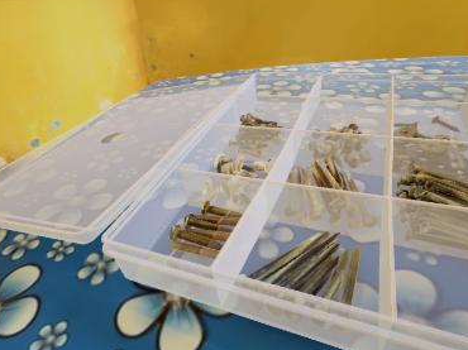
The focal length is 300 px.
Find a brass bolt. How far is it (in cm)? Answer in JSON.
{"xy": [181, 248], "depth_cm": 16.3}
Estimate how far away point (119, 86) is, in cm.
103.4
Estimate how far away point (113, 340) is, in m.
0.13
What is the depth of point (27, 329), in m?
0.14
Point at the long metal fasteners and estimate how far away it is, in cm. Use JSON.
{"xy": [294, 281], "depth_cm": 12.6}
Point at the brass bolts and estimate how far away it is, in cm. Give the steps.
Pixel: (215, 245)
Edges: (169, 231), (216, 240)
Span in pixels = sqrt((216 - 169)^2 + (240 - 231)^2) = 48 px
Actual span: about 2.7 cm
Depth = focal length * actual span / span in pixels = 300 * 2.7 / 48 = 16.9 cm
